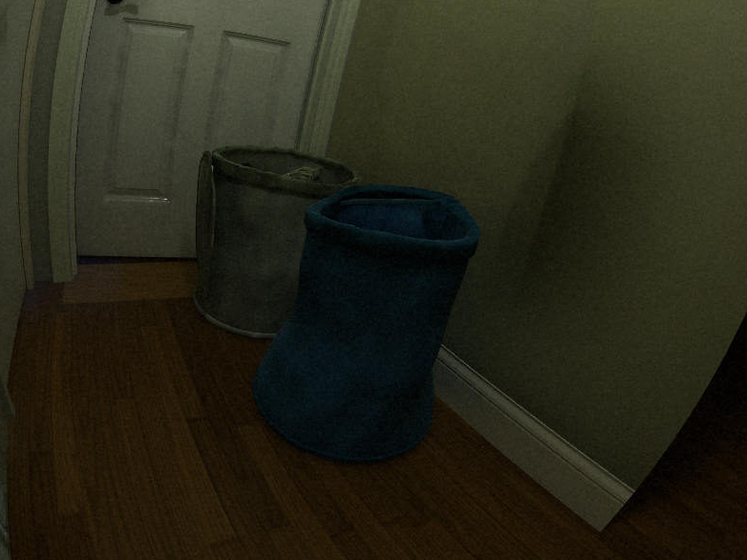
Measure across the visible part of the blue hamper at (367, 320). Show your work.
Real size ≈ 29.0 cm
Endpoints: (296, 302), (442, 340)
Size in the image = √((442 − 296)² + (340 − 302)²) = 151 px
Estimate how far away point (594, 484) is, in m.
0.709
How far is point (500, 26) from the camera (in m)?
0.904
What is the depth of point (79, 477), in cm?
52.7
